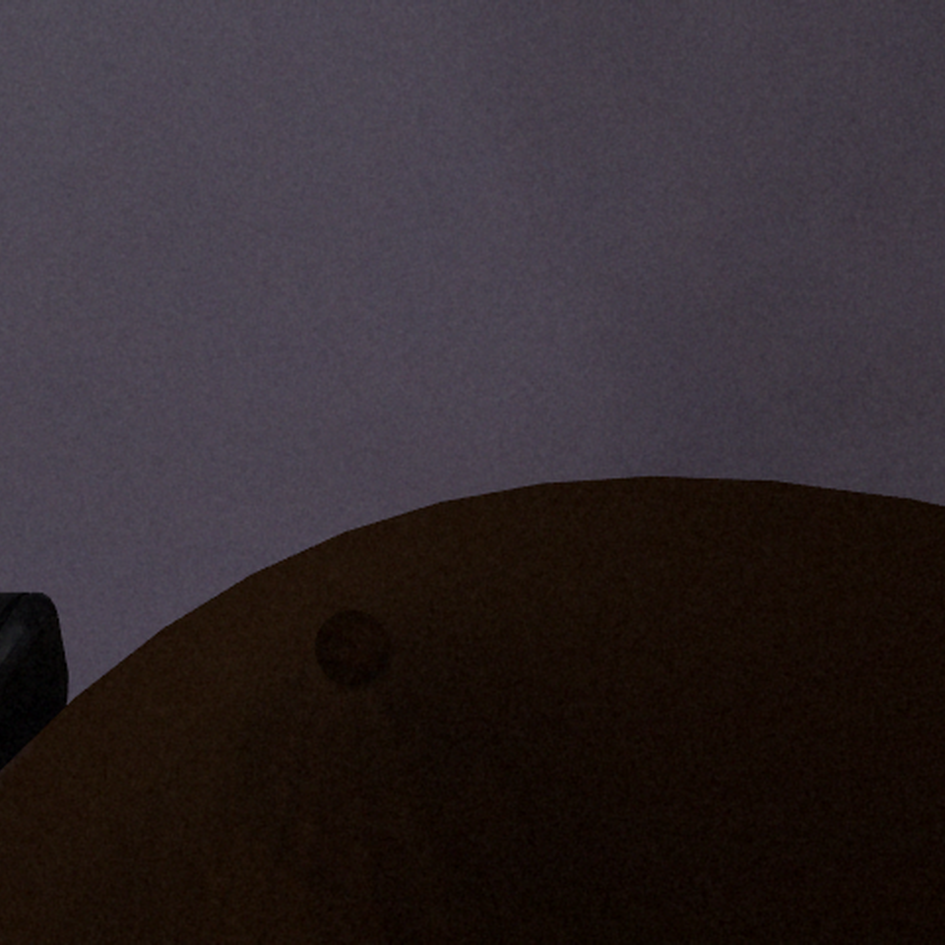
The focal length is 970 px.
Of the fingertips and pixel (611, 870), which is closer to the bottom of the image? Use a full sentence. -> Pixel (611, 870) is nearer the bottom of the image than the fingertips.
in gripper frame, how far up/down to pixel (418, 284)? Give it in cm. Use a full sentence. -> The up/down move of the end effector in its own frame that lines it up with pixel (418, 284) is 5.7 cm down.
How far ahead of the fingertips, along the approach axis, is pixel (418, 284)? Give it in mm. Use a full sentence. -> Counting only the direction the gripper points, pixel (418, 284) is ahead of the jaw tips by 363 mm.
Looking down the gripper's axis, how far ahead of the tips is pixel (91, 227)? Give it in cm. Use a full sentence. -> Counting only the direction the gripper points, pixel (91, 227) is ahead of the jaw tips by 38.8 cm.
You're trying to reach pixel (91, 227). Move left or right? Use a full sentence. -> To center on pixel (91, 227), the arm must translate left.
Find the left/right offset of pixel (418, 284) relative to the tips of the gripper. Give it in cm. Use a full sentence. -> Laterally, pixel (418, 284) lies away from the gripper tips by 3.2 cm right.
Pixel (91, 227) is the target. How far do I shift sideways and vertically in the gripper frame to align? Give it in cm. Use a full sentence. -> In the gripper frame, pointing the fingers straight at pixel (91, 227) calls for a shift of 12.0 cm left and 3.6 cm down.
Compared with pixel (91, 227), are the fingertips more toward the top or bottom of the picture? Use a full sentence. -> The fingertips are closer to the bottom edge than pixel (91, 227).
